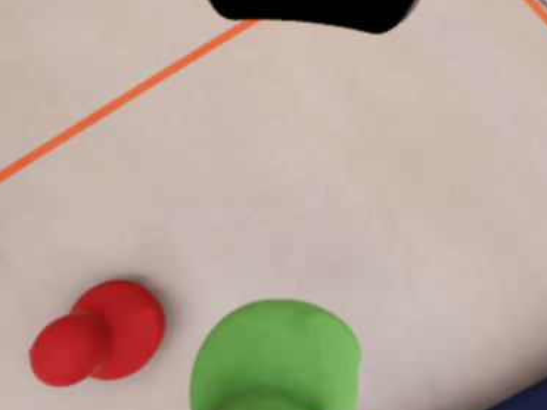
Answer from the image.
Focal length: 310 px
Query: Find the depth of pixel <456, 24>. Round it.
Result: 19 cm.
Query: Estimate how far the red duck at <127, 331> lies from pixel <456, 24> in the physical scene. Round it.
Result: 24 cm.
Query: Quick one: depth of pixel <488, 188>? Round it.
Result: 18 cm.
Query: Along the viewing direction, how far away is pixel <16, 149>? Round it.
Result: 16 cm.
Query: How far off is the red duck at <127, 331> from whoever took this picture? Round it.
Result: 13 cm.
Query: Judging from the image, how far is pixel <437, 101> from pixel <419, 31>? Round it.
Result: 4 cm.
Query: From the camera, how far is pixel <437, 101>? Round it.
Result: 18 cm.
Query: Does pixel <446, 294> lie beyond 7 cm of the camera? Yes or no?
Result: Yes.
